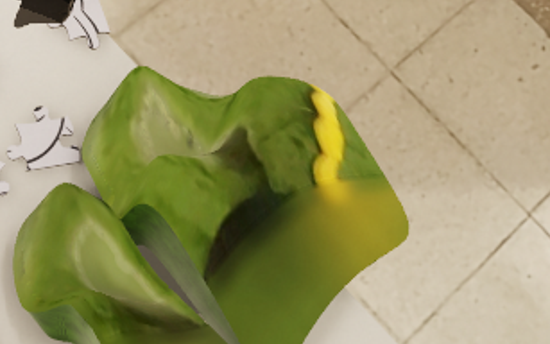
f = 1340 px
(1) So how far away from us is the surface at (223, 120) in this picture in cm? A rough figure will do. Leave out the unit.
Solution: 71
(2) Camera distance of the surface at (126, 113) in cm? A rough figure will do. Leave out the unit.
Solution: 70
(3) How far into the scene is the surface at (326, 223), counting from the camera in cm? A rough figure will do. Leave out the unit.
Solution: 69
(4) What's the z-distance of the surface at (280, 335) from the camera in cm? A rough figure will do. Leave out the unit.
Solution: 68
